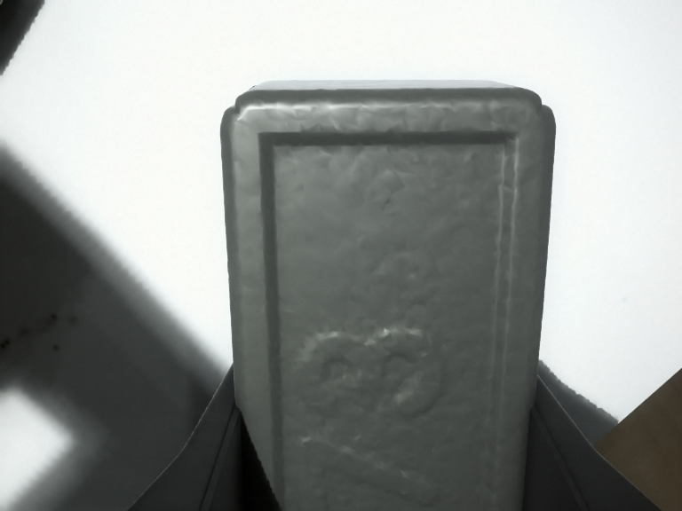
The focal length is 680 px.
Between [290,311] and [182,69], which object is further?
[182,69]

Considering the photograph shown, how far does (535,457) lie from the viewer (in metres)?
0.109

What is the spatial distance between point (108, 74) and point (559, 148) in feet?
0.320

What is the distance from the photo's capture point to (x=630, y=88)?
0.144 metres

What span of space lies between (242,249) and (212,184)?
0.163 feet

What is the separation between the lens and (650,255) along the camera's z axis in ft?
0.512

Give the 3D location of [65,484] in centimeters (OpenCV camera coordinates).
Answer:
(-7.0, 5.9, 17.3)

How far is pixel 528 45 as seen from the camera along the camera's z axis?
5.54 inches

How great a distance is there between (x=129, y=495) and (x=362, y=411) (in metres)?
0.093

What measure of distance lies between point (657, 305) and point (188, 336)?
11.1 centimetres

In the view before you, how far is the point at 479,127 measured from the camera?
9.8cm

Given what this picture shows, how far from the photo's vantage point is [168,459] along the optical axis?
0.171m

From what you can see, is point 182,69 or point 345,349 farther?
point 182,69

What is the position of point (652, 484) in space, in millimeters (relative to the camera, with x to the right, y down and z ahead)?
(240, 177, 522)

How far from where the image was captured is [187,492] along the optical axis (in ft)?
0.307

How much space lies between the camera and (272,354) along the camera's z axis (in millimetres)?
108

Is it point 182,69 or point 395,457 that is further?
point 182,69
